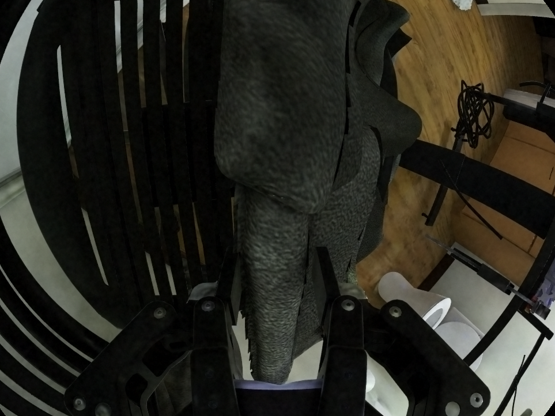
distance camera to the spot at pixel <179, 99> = 22.2 cm
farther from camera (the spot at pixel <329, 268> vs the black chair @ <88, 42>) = the black chair @ <88, 42>
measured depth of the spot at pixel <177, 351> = 7.8 cm
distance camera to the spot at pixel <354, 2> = 6.8 cm
